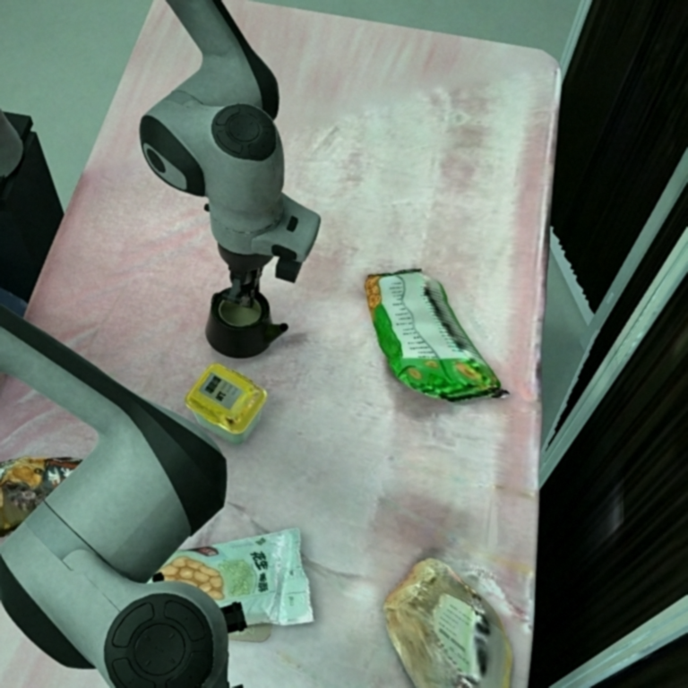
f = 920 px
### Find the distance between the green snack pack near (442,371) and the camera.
1.265 meters

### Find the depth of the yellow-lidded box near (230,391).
1.180 meters

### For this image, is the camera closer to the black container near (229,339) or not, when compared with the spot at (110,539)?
nope

